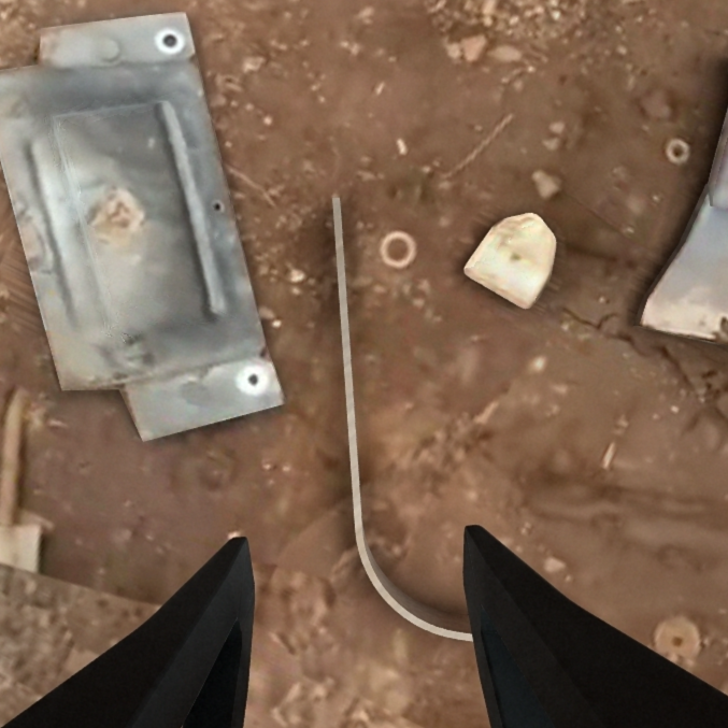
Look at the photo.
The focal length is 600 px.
<question>Give an estimate of the distance between the grey flat chisel at (712, 266) and the cream-white angular chunk at (500, 256). (in cm)</question>
<answer>about 9.4 cm</answer>
<question>Can you tell how far the grey metal cover plate at (185, 343) is from the camera? (in cm)</question>
<answer>about 26.7 cm</answer>
<question>Find the distance between the grey flat chisel at (712, 266) and the camera. (in cm)</question>
<answer>about 26.9 cm</answer>
<question>Find the depth of pixel (444, 481). (in cm)</question>
<answer>about 27.5 cm</answer>
<question>Determine the distance from the grey bent flat bar at (404, 602) to the grey metal cover plate at (185, 343). (in cm)</question>
<answer>about 14.9 cm</answer>
<question>Could you estimate how far the grey bent flat bar at (404, 602) is from the camera? (in cm)</question>
<answer>about 26.3 cm</answer>
